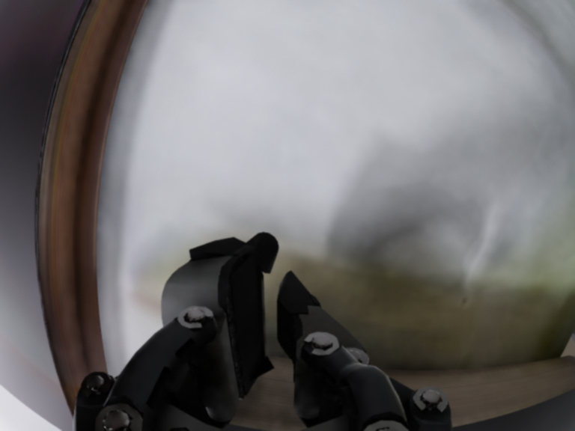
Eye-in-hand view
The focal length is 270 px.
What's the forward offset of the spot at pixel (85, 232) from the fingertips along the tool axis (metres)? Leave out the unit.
0.024
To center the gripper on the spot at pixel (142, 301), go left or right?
left
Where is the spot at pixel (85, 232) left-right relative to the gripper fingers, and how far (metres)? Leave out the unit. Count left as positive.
0.120
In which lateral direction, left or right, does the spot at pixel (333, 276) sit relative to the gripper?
right
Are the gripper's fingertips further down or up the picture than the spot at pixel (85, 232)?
down
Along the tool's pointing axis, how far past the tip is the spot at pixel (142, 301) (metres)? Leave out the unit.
0.020
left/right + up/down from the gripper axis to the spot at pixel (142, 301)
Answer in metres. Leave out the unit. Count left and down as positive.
(0.084, 0.028)
